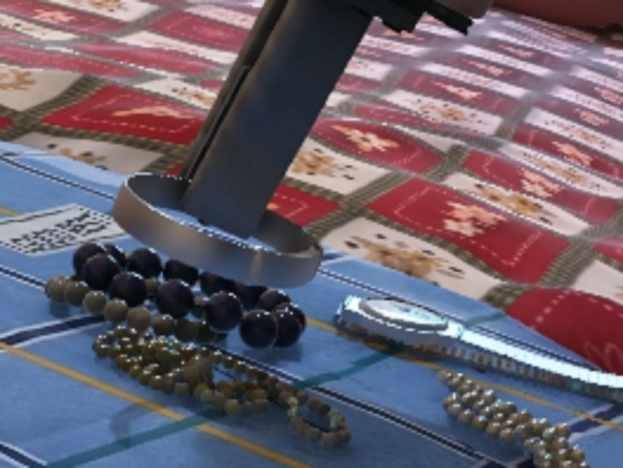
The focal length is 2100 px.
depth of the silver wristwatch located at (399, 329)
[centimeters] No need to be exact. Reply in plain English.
Approximately 80 centimetres.

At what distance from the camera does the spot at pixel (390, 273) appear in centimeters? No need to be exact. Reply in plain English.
95 centimetres from the camera.

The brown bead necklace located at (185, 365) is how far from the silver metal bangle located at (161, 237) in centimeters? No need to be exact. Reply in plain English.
Looks like 9 centimetres.

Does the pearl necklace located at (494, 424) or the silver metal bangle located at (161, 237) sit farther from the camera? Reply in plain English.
The pearl necklace, it's more distant.

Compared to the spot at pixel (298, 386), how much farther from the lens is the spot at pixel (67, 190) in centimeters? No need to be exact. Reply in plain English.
I'd say 23 centimetres.

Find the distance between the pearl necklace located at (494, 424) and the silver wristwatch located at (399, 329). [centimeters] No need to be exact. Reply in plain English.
They're about 9 centimetres apart.

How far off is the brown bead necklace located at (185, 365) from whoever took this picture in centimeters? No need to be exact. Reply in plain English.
It's roughly 71 centimetres from the lens.

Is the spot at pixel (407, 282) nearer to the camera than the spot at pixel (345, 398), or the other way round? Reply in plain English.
The spot at pixel (345, 398) is nearer.

